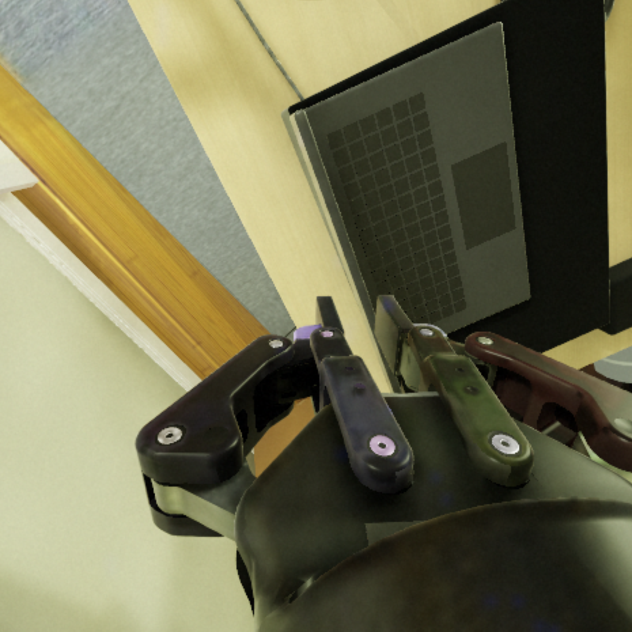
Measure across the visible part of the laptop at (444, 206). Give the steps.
True size ~ 33.6 cm
Endpoints: (394, 68), (485, 316)
Apparent size = sqrt((485 - 394)**2 + (316 - 68)**2) = 264 px
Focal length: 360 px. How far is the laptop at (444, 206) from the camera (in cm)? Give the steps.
Depth = focal length * true size / apparent size = 360 * 33.6 / 264 = 45.8 cm
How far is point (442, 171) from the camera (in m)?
0.413
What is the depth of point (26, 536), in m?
0.696
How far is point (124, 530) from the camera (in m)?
0.888
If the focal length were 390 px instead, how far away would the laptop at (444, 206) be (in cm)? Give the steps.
Depth = focal length * true size / apparent size = 390 * 33.6 / 264 = 49.6 cm
